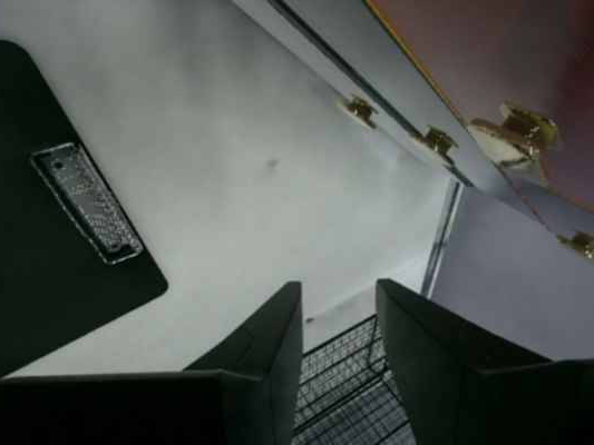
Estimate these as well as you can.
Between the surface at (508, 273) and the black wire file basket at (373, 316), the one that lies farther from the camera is the surface at (508, 273).
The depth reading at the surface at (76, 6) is 7.9 inches.
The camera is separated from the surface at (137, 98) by 9.5 inches.
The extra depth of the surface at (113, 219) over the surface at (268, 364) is 8.3 inches.
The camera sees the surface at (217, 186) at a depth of 12.1 inches.
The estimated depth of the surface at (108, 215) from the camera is 10.7 inches.
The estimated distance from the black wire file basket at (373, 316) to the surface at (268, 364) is 17.9 inches.
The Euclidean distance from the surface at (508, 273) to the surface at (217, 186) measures 19.3 inches.
